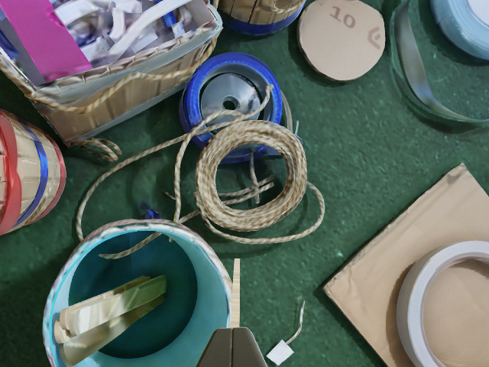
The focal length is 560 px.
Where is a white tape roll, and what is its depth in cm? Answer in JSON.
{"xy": [409, 292], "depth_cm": 35.3}
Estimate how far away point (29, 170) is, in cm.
25.9
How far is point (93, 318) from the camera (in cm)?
23.4
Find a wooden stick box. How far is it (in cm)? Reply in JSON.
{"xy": [145, 77], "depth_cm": 24.8}
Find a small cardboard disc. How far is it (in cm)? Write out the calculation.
Location: (325, 34)
Opposite edges: (297, 41), (384, 41)
Size in the image = 384 - 297 = 87 px
True size ~ 6.1 cm
Depth = focal length * true size / size in the image = 560 * 6.1 / 87 = 39.3 cm
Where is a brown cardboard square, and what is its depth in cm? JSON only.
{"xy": [396, 252], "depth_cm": 37.0}
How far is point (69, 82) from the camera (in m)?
0.232
